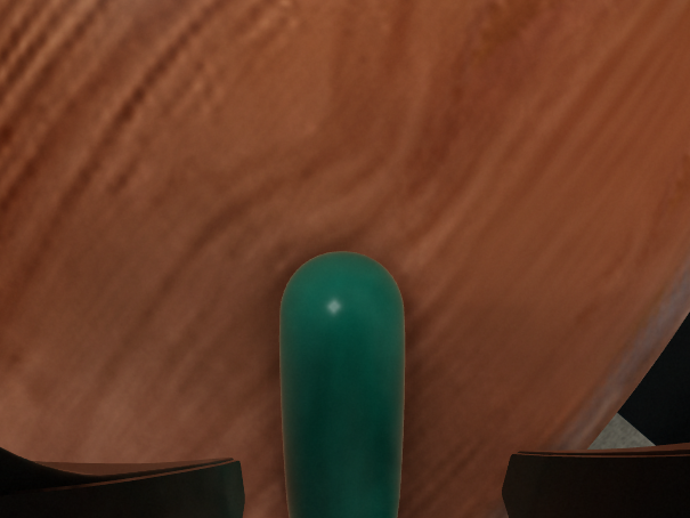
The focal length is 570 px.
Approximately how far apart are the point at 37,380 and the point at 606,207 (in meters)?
0.146

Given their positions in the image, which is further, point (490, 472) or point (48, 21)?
point (490, 472)

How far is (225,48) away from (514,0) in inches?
2.63

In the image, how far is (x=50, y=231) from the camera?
0.395 ft

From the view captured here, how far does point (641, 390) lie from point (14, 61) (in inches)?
17.33

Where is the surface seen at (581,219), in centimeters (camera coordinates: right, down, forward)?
(5.6, -0.8, 12.7)

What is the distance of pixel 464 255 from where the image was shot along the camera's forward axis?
0.127 meters

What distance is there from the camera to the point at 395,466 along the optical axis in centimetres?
11.2

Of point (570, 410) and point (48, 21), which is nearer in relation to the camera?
point (48, 21)

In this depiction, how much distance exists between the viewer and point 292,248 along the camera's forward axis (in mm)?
124

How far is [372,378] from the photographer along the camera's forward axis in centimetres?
10.4

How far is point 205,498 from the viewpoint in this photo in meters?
0.075

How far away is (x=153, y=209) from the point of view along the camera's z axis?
0.121 meters

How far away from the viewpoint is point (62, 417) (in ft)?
0.422

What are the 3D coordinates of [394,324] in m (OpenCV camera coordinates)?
(0.009, 0.012, 0.106)

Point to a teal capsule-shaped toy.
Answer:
(325, 372)

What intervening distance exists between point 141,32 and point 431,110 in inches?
2.64
